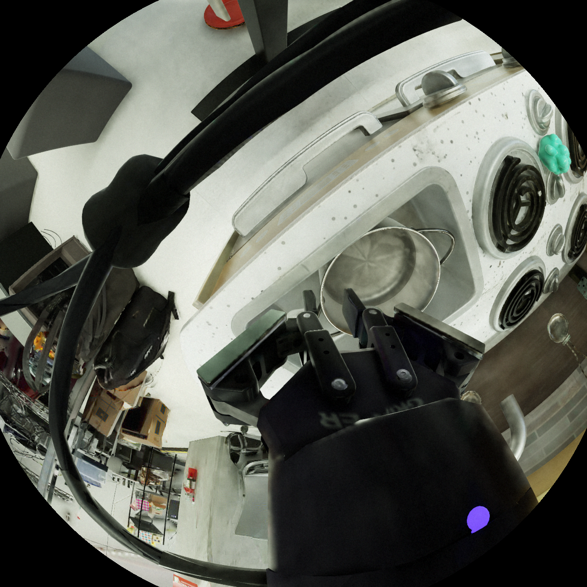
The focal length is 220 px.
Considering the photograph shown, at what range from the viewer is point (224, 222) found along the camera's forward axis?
70.8 cm

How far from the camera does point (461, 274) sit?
0.695ft

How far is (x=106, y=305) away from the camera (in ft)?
1.862

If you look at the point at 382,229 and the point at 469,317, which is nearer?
the point at 382,229

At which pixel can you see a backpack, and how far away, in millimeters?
(147, 323), 778 millimeters

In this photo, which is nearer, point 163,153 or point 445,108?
point 445,108

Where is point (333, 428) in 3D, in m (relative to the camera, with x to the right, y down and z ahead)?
(0.013, 0.043, 0.061)

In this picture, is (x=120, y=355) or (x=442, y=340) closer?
(x=442, y=340)

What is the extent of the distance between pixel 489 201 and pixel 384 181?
112 millimetres

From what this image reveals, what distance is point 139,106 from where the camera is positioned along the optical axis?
1.382 feet

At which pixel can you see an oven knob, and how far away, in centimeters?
(430, 83), 11.9 centimeters

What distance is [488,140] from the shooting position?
10.6 centimetres

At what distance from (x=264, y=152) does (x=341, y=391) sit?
2.288ft

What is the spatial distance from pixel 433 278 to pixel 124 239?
0.248 metres

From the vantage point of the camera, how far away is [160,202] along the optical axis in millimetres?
24

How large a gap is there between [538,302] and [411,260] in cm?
30.8

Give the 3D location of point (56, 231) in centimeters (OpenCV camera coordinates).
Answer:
(-118.3, -31.0, 61.8)

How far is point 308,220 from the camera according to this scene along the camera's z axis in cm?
15.6

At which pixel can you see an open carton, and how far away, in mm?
[146,424], 1293 mm

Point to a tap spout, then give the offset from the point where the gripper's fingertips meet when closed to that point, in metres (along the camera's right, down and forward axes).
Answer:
[511, 408], offset (0.190, 0.109, -0.049)

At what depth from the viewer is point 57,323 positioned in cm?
40.6
